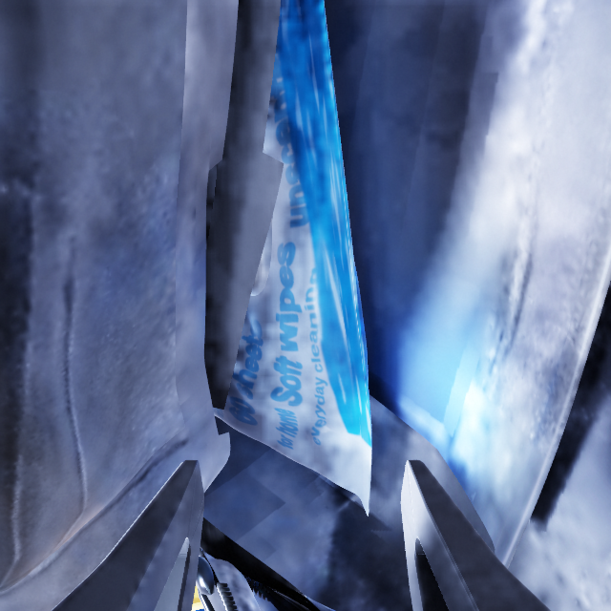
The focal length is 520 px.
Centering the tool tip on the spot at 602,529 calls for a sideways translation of 7.9 centimeters right.
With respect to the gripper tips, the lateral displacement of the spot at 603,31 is 6.3 centimeters right.
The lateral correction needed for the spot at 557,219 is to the right.
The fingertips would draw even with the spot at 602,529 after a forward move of 0.8 centimeters.
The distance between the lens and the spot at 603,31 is 10.9 centimeters.
